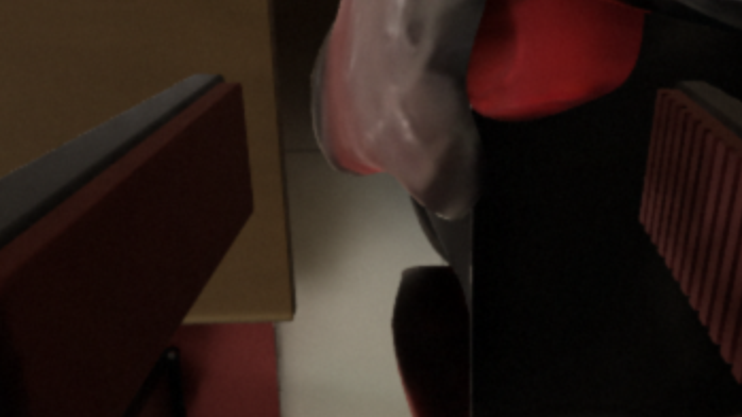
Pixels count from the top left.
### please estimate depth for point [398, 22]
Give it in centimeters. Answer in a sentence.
I'd estimate 18.1 cm.

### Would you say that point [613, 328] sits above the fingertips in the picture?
No.

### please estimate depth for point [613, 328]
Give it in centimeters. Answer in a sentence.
I'd estimate 32.8 cm.

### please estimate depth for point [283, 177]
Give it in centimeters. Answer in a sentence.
I'd estimate 30.7 cm.

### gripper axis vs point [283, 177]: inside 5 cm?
no

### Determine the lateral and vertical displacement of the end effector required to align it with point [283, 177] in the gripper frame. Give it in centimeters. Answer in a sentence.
You'd move 6.6 cm left and 6.3 cm down.

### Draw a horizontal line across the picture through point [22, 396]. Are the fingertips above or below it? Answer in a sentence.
In the picture, the fingertips are above point [22, 396].

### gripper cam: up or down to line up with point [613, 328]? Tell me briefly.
Down, toward point [613, 328].

